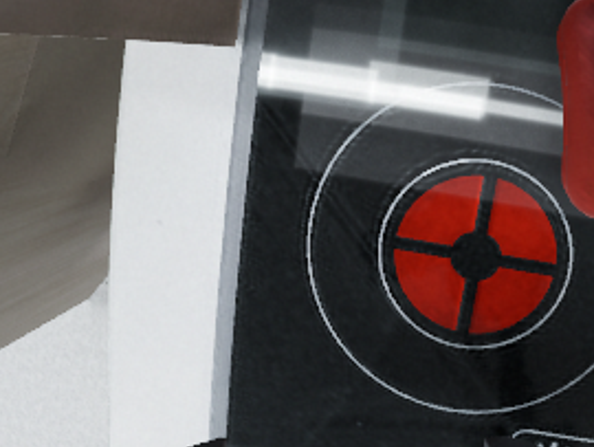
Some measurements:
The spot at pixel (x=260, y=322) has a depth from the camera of 24.1 centimeters.
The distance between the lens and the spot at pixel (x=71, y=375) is 97.1 centimeters.
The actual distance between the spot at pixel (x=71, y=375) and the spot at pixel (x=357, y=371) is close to 82.9 centimeters.
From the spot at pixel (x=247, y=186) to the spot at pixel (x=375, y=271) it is 5.0 centimeters.
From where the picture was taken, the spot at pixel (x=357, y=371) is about 23.5 centimeters away.
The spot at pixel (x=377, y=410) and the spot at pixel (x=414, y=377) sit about 1.8 centimeters from each other.
